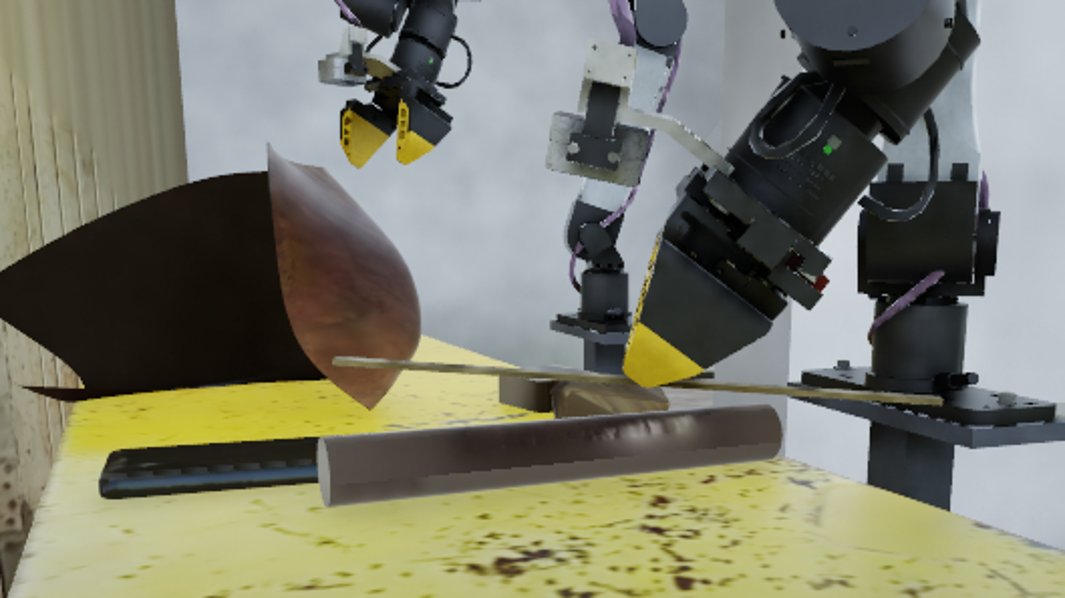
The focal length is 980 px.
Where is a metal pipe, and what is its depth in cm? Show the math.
Location: (472, 452)
Opposite edges: (546, 419), (553, 482)
Apparent size = sqrt((553 - 546)^2 + (482 - 419)^2) = 63 px
Real size ≈ 2.9 cm
Distance from the camera = focal length * real size / apparent size = 980 * 2.9 / 63 = 45.1 cm
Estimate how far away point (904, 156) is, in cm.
61.7
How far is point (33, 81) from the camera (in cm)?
144.4
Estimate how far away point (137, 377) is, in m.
0.703
